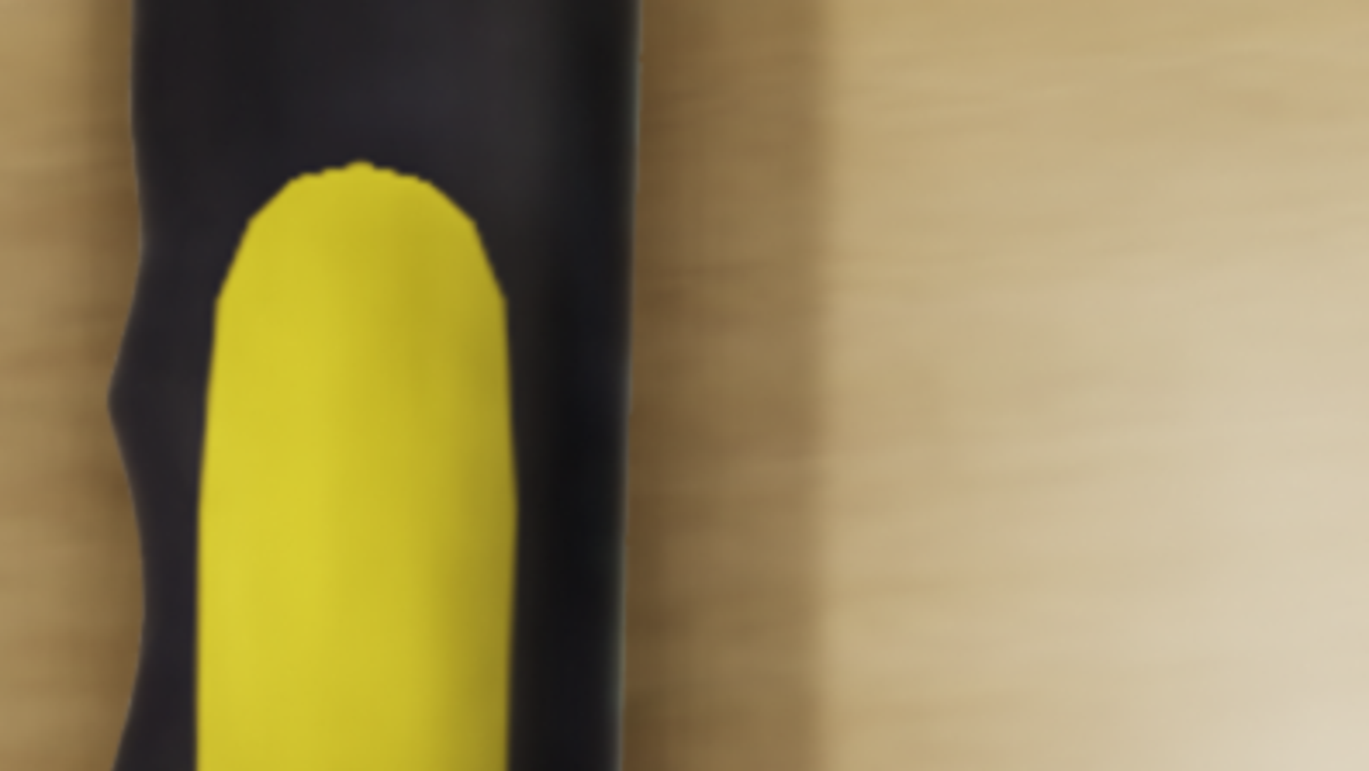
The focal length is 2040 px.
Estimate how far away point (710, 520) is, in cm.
11.8
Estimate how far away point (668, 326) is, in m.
0.120
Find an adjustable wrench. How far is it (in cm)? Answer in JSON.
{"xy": [323, 164], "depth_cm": 10.0}
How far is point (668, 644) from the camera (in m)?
0.116
